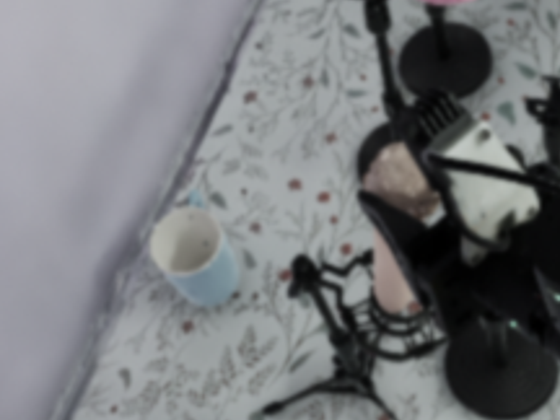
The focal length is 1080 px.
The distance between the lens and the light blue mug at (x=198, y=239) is 124 cm.
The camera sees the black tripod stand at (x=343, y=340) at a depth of 102 cm.
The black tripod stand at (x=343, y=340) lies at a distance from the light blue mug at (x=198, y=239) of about 28 cm.
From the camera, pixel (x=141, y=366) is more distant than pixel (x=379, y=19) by 21 cm.
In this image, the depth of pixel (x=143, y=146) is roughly 129 cm.
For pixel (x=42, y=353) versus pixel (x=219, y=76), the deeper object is pixel (x=219, y=76).
